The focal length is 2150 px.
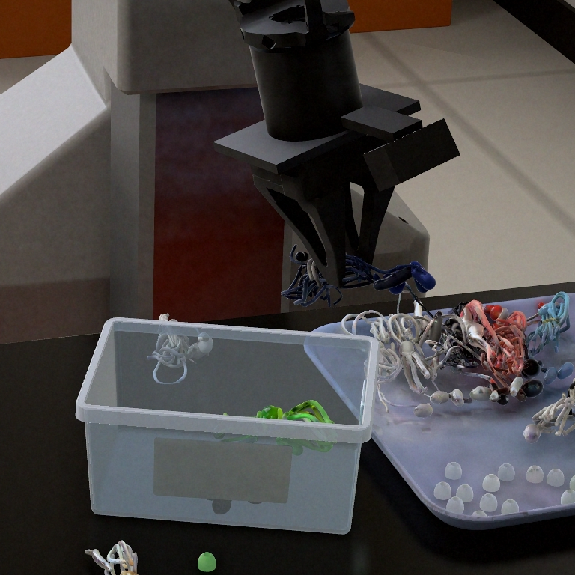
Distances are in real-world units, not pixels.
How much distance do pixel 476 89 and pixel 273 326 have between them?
1776mm

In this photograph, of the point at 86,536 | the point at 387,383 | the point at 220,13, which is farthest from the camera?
the point at 220,13

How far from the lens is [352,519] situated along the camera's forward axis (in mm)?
1281

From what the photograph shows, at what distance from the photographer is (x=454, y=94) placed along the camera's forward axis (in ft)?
10.51

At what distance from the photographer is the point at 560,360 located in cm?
147.3

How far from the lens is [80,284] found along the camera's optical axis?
1.80m

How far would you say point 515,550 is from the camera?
1.26 meters

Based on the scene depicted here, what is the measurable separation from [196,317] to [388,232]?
263mm

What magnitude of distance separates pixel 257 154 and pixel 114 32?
1.228 feet

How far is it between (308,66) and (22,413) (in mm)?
331

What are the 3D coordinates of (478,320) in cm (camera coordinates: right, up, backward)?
(12.8, -2.2, -145.2)

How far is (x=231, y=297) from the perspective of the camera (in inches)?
65.78

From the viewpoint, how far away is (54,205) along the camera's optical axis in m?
1.78

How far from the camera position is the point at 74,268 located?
1.79 m

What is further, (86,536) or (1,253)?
(1,253)

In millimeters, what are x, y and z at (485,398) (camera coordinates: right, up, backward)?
(129, -72, -1398)

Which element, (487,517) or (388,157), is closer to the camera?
(388,157)
